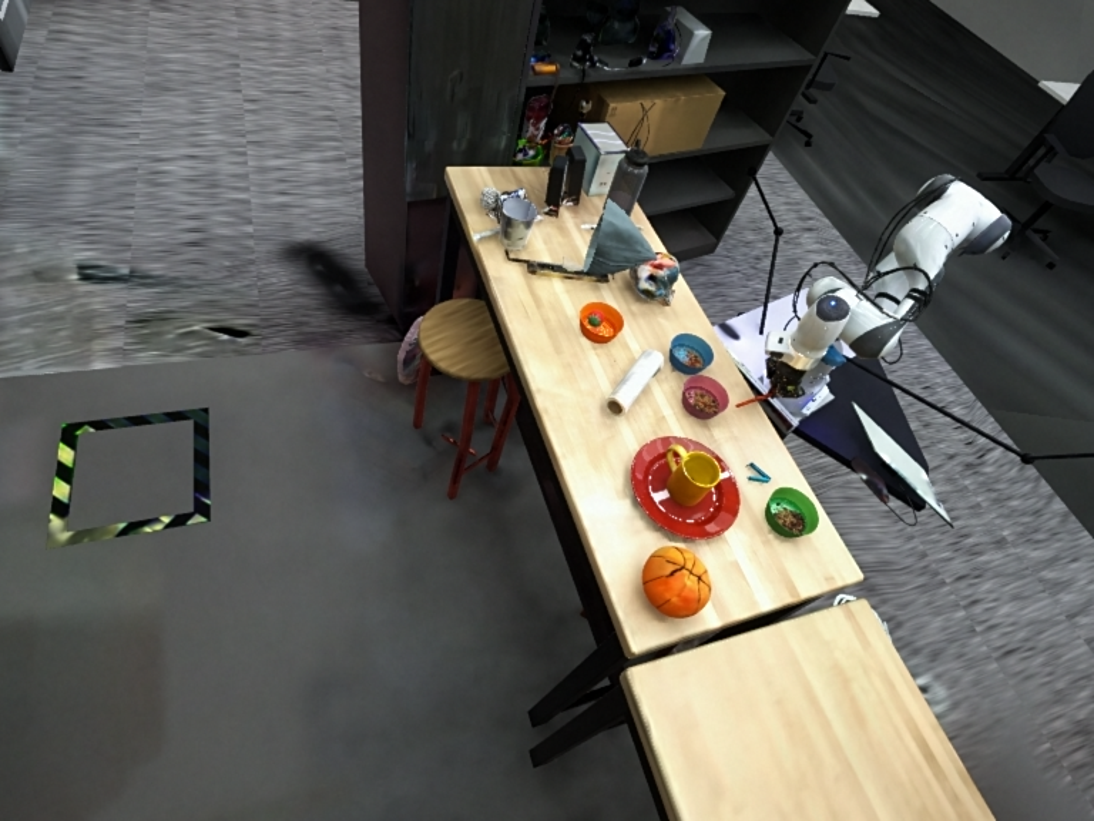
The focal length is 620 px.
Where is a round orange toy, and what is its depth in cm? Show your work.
Pixel: (675, 566)
Edge pixels: (652, 605), (699, 558)
Apparent span = sqrt((699 - 652)^2 + (605 - 558)^2) = 66 px
True span: about 12.7 cm
Depth = focal length * true span / apparent span = 620 * 12.7 / 66 = 119.3 cm
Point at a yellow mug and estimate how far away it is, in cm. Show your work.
Pixel: (683, 476)
Edge pixels: (693, 452), (693, 505)
Apparent span = 505 - 452 = 53 px
True span: about 11.9 cm
Depth = focal length * true span / apparent span = 620 * 11.9 / 53 = 139.2 cm
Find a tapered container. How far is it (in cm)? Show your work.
Pixel: (516, 208)
Edge pixels: (505, 247), (523, 198)
Apparent span = sqrt((523 - 505)^2 + (247 - 198)^2) = 52 px
True span: about 14.3 cm
Depth = focal length * true span / apparent span = 620 * 14.3 / 52 = 170.5 cm
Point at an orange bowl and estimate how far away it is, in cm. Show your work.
Pixel: (611, 314)
Edge pixels: (580, 322), (623, 322)
Apparent span = 623 - 580 = 43 px
True span: about 11.5 cm
Depth = focal length * true span / apparent span = 620 * 11.5 / 43 = 165.8 cm
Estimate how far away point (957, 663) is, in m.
2.37
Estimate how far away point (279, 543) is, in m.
2.10
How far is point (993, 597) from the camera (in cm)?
258.7
